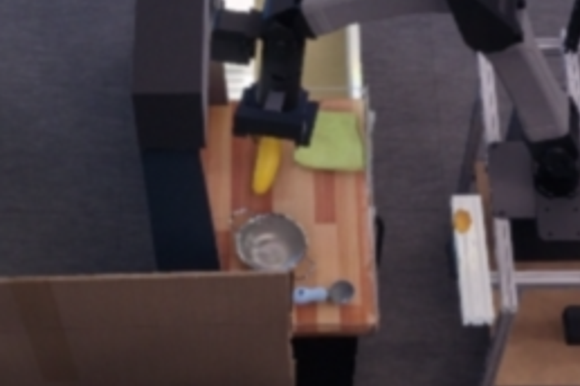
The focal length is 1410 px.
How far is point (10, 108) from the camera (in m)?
2.722
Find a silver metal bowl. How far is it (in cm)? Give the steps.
Pixel: (259, 250)
Endpoints: (234, 234), (305, 250)
Size in the image = √((305 − 234)² + (250 − 234)²) = 73 px
Real size ≈ 10.0 cm
Distance = focal length × real size ÷ size in the image = 1410 × 10.0 ÷ 73 = 193.2 cm
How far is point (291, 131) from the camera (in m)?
1.786
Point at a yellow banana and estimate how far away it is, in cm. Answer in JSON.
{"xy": [266, 149], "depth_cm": 199.0}
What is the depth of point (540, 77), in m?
1.772
